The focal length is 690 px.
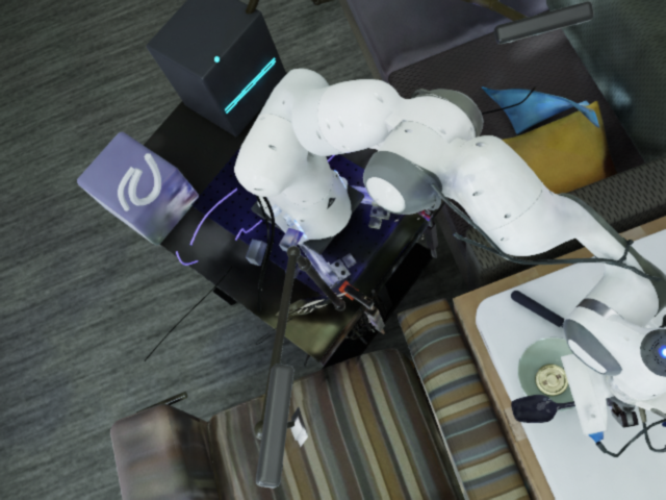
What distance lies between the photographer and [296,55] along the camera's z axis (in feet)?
9.020

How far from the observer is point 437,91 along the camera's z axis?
1043mm

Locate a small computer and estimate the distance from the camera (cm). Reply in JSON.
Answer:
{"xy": [195, 44], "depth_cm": 156.3}

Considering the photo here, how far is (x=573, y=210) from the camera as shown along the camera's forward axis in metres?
0.998

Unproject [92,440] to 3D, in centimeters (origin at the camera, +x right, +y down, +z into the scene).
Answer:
(-80.3, 63.3, 230.3)

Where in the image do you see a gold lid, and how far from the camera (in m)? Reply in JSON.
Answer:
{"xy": [545, 382], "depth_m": 1.428}

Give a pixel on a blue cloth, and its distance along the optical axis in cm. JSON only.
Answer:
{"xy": [524, 115], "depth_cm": 187.8}

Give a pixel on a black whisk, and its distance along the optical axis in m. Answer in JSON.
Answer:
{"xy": [515, 294], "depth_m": 1.500}

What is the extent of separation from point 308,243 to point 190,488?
62.5cm

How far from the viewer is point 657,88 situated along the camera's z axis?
1.665 m

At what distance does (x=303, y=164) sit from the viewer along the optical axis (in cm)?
125.9

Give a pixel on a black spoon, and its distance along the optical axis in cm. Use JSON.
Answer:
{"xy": [520, 409], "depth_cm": 131.2}

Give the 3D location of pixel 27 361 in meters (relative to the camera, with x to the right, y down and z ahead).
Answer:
(-1.087, 0.398, 2.458)

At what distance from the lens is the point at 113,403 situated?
2.337 m

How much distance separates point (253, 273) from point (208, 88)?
43.1 cm

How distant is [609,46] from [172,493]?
1546mm

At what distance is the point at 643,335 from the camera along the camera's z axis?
0.990 metres

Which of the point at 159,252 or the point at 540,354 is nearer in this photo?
the point at 540,354

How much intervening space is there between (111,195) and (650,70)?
4.297 feet

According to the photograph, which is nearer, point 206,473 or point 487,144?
point 487,144

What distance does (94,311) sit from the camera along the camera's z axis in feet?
8.149

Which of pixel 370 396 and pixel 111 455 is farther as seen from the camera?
pixel 111 455
